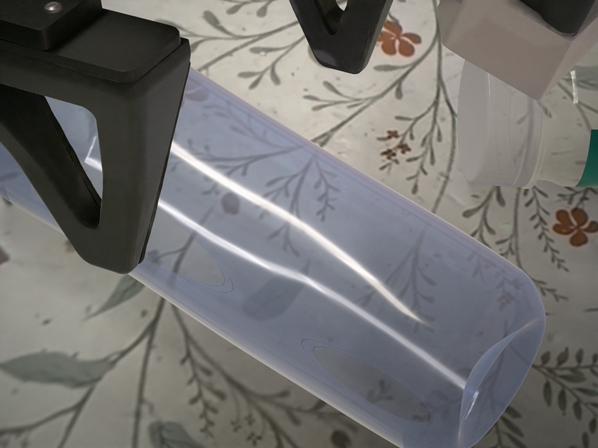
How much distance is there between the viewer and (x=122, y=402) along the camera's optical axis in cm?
58.6

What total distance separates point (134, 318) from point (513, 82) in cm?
16.2

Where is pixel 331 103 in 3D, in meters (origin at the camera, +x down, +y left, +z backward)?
(-0.036, -0.010, -0.676)

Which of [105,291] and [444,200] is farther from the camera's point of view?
[444,200]

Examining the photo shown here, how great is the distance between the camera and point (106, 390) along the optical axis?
0.59 m

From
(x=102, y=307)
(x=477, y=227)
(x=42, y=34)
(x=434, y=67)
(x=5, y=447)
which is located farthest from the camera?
(x=434, y=67)

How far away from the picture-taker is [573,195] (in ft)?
2.18

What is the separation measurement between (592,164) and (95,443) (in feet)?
0.53

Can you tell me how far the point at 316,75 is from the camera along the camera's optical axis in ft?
2.24

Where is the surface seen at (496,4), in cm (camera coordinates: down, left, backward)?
(-4.5, -4.1, -47.2)

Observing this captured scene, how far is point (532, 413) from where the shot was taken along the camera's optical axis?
0.60m

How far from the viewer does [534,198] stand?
2.167ft

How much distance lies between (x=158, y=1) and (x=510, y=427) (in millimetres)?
185

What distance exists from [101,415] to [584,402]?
0.426ft

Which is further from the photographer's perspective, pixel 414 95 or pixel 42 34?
pixel 414 95

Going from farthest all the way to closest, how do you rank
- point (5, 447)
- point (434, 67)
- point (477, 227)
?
point (434, 67) > point (477, 227) > point (5, 447)

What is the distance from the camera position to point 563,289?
0.64 metres

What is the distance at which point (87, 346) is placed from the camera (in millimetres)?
597

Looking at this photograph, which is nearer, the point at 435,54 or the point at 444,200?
the point at 444,200

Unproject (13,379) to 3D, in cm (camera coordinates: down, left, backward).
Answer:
(4.0, 7.4, -58.6)

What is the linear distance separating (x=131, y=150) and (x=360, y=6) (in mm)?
114

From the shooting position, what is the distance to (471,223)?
0.65 metres

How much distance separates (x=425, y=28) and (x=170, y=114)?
225 millimetres
